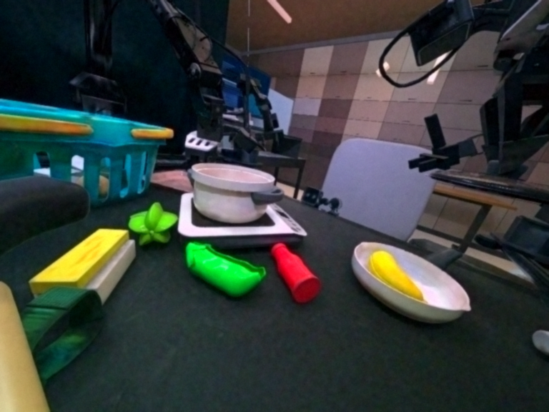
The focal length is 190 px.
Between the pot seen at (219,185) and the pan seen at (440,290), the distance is 11.7 inches.
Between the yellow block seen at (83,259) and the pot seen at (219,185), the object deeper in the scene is the pot.
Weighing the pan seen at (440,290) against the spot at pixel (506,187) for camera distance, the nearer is the spot at pixel (506,187).
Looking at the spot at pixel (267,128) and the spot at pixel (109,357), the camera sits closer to the spot at pixel (109,357).
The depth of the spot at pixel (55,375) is 4.3 inches.
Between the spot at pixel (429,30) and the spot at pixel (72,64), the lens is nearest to the spot at pixel (429,30).
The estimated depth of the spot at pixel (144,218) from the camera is 8.9 inches.
